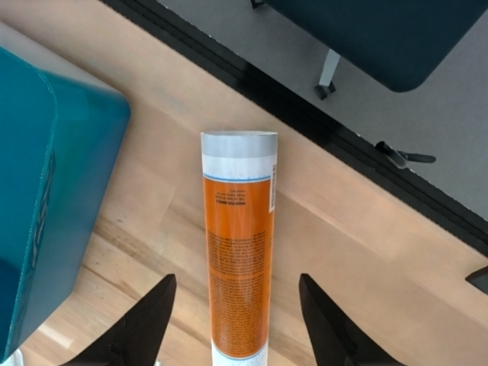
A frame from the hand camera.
Estimate the distance between the fingertips and the orange sealant tube at <247, 245>. No need to be exact. Spell it out.
=> two centimetres
need to line the fingers up with the spot at pixel <55, 212>, which way, left or right?
=> left
Break down the path from the hand to the spot at pixel <242, 101> into its three gripper-frame parts. No need to be exact. Spell it out.
=> right zero centimetres; up ten centimetres; forward seven centimetres
my fingertips and the spot at pixel <213, 139>, less than 10 centimetres apart? (yes/no)
=> yes
Please report the up or down distance, in the wrist camera image, between the gripper's pointing line and the spot at pixel <55, 212>. No need to be exact. Spell it out.
=> up three centimetres
